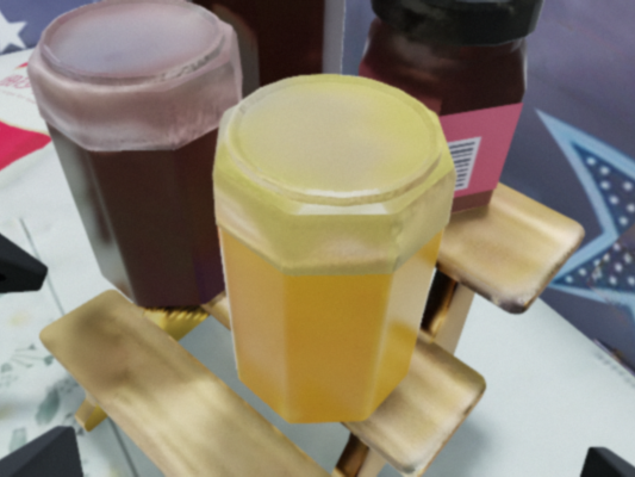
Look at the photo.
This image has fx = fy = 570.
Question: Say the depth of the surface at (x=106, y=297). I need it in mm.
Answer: I'd estimate 320 mm.

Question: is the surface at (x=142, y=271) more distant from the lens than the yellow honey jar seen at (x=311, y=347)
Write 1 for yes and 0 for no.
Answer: 1

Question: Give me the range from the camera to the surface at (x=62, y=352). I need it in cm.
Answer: The camera is 29.5 cm from the surface at (x=62, y=352).

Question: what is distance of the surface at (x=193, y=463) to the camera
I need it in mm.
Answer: Close to 256 mm.

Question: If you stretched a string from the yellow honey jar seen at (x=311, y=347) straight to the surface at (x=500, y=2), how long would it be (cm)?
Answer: About 11.6 cm.

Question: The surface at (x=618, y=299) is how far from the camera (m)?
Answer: The surface at (x=618, y=299) sits about 0.349 m away.

